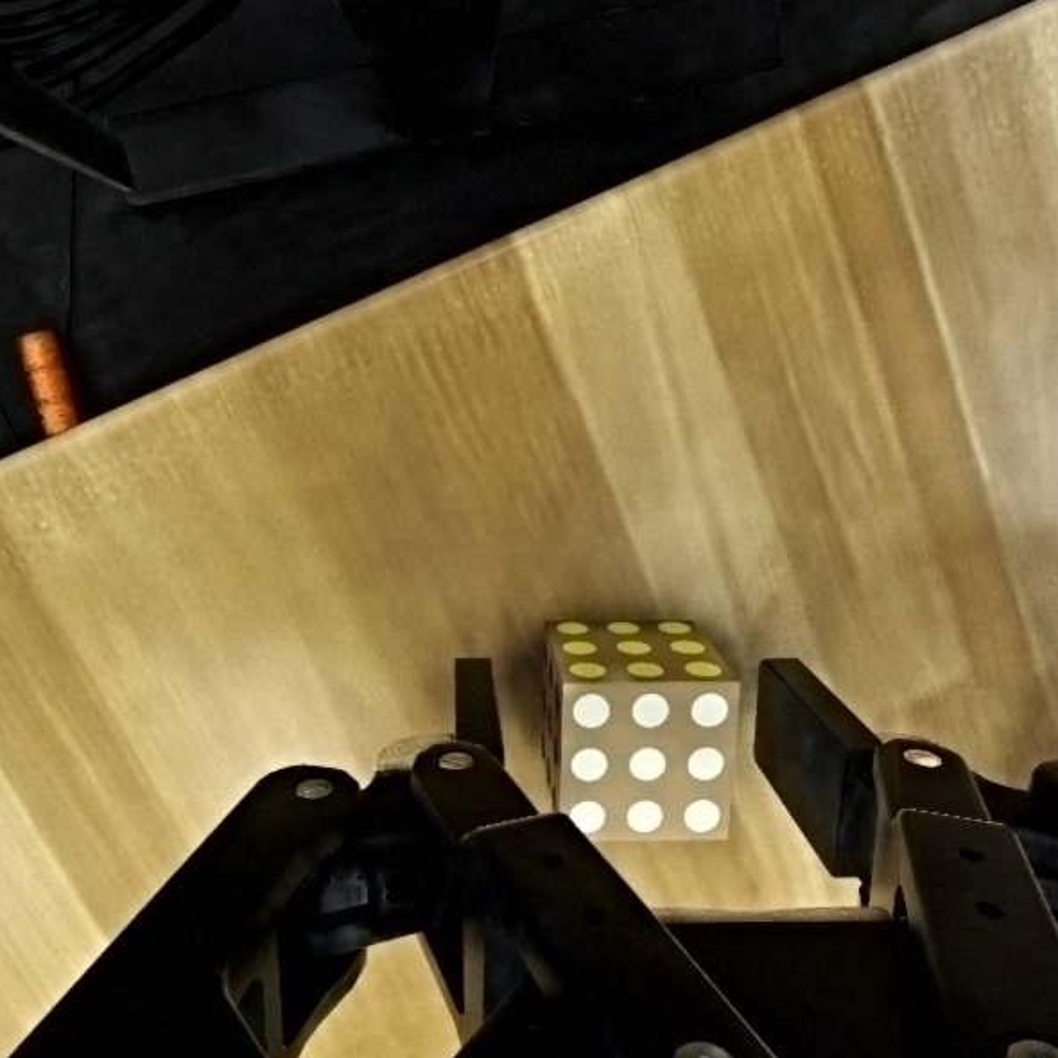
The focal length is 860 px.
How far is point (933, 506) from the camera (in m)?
0.165
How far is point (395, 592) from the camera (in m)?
0.167
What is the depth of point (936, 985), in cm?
7.4
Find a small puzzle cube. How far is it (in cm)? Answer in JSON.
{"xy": [662, 768], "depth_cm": 14.4}
